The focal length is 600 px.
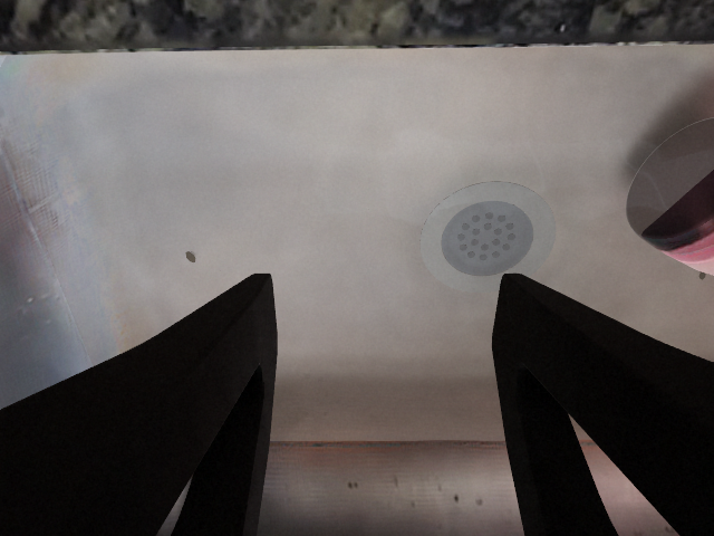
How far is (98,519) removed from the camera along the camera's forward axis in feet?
0.114

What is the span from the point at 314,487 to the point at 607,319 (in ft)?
1.223

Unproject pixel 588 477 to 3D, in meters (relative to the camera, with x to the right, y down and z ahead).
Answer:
(0.029, 0.026, 0.075)

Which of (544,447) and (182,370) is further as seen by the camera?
(544,447)

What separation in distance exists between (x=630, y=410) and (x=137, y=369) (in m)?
0.042

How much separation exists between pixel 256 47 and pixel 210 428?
0.450 feet

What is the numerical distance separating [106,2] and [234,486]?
0.142 metres

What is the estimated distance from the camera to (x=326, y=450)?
420mm

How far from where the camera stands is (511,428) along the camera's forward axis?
3.31 inches

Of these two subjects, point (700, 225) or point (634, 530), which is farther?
point (634, 530)

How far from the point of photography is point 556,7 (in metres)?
0.162

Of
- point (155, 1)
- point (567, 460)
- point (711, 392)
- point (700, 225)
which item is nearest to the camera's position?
point (711, 392)

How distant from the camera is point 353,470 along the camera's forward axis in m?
0.411

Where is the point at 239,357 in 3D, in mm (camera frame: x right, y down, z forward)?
(-13, 10, 67)

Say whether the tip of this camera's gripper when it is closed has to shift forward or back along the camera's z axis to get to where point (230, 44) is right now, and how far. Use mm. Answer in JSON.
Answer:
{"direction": "forward", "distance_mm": 74}

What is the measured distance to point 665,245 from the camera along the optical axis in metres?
0.304

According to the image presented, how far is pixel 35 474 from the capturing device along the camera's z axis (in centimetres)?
3.4

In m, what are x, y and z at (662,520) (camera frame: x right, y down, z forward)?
(0.199, 0.165, 0.389)

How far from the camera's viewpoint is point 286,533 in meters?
0.387

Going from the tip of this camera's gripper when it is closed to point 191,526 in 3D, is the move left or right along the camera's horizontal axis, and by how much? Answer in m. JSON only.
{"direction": "left", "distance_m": 0.024}

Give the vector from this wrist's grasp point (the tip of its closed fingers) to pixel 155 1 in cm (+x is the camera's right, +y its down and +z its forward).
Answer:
(-5.9, -7.8, 6.7)

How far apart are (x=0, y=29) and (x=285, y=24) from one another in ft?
0.261

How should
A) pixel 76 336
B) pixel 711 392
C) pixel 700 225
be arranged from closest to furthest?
pixel 711 392 → pixel 700 225 → pixel 76 336

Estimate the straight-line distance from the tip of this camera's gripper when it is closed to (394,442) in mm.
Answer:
350

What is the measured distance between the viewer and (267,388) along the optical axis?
0.085m

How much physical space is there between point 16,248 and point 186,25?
0.650 feet
